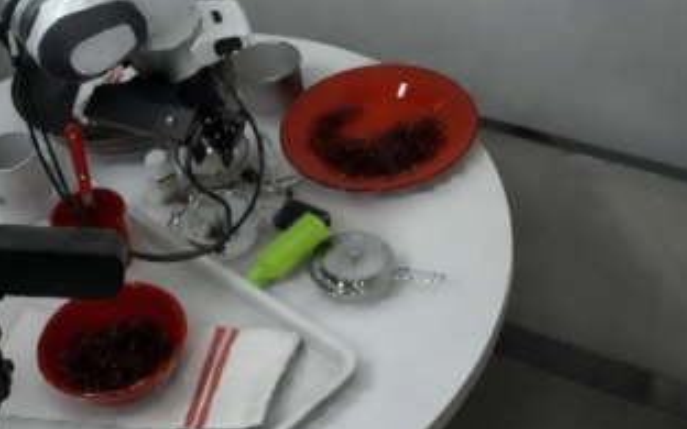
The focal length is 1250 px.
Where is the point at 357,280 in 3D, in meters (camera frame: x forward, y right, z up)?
(1.420, 0.016, -0.074)

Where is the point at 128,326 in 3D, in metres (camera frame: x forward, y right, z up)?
(1.415, -0.242, -0.126)

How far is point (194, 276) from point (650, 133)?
2.261 feet

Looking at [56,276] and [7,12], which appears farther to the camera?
[7,12]

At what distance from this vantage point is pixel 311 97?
66.69 inches

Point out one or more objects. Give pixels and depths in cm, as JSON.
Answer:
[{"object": "red bowl", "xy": [56, 331], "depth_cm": 138.2}, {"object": "small white shaker", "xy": [161, 163], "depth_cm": 155.5}, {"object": "red plate", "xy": [379, 97], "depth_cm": 170.7}]

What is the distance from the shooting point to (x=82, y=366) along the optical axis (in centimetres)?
138.8

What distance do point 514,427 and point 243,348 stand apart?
3.001 ft

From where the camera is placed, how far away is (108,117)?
1.30 m

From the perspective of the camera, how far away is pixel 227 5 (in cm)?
133.5

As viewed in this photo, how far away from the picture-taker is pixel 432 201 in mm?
1550

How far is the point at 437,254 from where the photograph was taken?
1.48 meters

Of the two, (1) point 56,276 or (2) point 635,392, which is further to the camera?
(2) point 635,392

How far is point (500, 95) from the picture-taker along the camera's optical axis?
185.5 centimetres

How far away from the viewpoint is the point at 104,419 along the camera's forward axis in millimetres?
1345

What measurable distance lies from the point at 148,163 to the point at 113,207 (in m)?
0.08

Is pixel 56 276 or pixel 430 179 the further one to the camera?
pixel 430 179

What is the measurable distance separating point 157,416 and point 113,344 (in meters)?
0.11
